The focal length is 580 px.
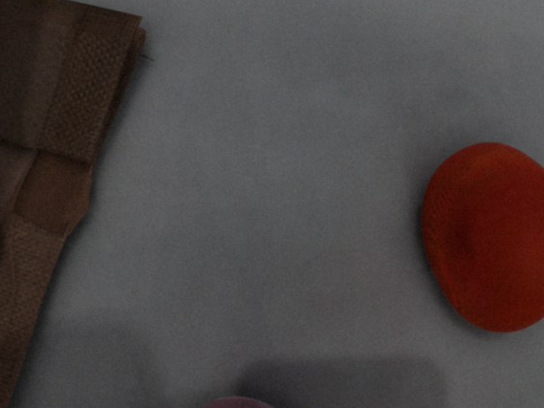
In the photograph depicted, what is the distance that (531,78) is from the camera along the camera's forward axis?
356mm

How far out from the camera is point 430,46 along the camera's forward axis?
0.342 meters

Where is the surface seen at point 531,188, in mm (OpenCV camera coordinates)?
(127, -9, 264)

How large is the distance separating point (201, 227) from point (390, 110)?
0.128 meters

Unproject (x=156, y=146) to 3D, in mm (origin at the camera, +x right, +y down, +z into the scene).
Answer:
(-57, -29, 283)

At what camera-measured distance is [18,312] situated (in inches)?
9.21

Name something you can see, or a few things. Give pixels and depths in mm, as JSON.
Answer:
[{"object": "red round fruit", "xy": [495, 215], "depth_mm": 261}]

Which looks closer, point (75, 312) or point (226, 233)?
point (75, 312)

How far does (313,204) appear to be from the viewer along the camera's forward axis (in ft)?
0.960

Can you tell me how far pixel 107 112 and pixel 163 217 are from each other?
5.7 cm

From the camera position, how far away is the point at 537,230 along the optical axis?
258 mm

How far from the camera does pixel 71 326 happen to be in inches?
9.78

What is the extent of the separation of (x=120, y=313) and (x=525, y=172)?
207 millimetres

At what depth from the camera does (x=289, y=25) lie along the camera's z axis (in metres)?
0.322

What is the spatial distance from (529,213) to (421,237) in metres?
0.063

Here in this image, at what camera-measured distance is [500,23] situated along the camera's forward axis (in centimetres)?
36.4
